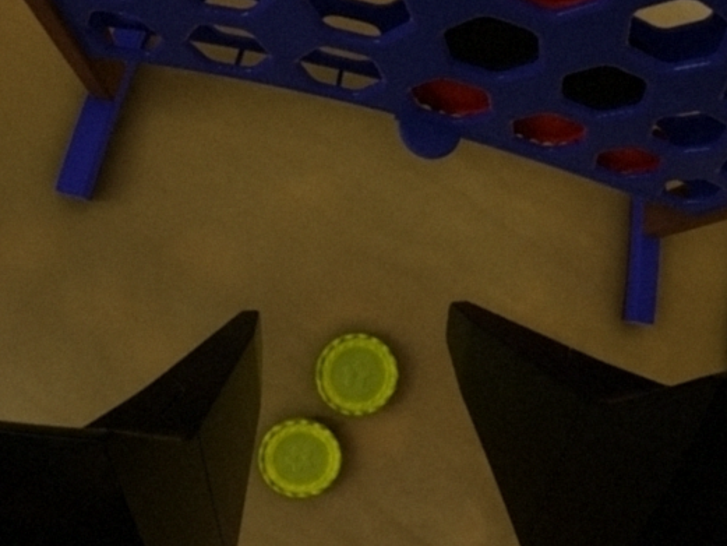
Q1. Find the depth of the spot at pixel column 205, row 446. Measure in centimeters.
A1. 6cm

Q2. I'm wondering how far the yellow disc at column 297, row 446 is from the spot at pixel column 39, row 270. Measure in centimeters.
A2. 13cm

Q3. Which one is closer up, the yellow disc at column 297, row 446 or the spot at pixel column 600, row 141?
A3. The spot at pixel column 600, row 141

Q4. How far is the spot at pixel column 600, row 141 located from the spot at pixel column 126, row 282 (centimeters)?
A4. 18cm

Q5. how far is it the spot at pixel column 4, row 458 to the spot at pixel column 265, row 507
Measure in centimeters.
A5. 17cm

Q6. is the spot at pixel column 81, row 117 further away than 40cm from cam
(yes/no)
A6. No

